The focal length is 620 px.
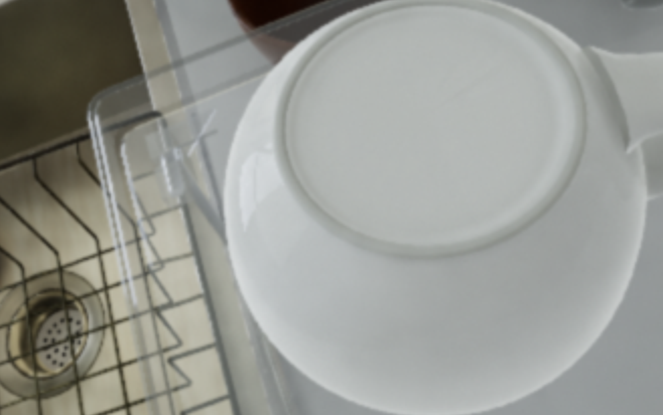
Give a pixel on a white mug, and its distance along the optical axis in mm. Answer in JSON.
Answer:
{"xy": [391, 202], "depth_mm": 118}

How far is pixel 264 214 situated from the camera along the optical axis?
127mm

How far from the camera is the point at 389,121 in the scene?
0.410 ft

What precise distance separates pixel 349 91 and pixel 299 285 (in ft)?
0.13

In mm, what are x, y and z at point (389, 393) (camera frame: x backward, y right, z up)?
(-140, 13, -42)

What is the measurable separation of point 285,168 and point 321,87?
0.066 feet

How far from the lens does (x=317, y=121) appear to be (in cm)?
12.7

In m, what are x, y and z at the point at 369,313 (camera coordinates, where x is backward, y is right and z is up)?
(-0.120, 0.007, -0.020)

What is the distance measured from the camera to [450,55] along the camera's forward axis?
0.13 m

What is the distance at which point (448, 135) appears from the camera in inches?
4.82

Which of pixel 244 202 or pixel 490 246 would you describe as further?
pixel 244 202

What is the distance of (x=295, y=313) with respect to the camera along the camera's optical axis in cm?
13.0

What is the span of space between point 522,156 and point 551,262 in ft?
0.07

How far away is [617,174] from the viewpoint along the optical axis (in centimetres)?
12.4

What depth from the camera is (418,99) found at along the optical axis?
126 mm
